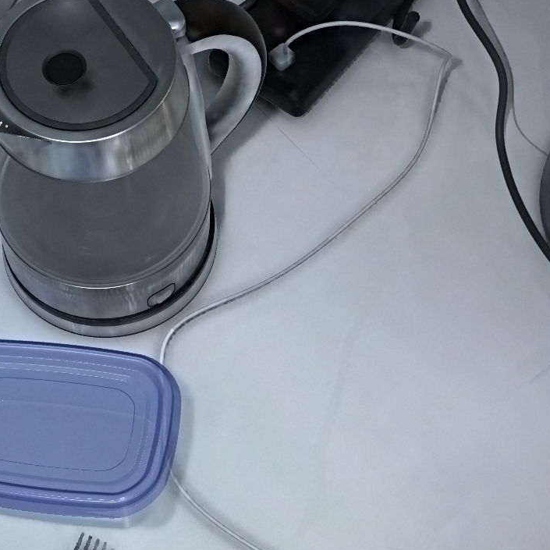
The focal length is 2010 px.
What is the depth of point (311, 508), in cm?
136.6
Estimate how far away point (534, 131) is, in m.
1.492
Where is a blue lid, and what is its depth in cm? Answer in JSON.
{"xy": [55, 444], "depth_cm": 132.2}
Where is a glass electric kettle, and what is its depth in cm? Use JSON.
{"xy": [124, 61], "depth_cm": 125.5}
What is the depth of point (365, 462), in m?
1.379
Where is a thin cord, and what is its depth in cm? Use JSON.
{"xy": [413, 160], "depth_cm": 148.2}
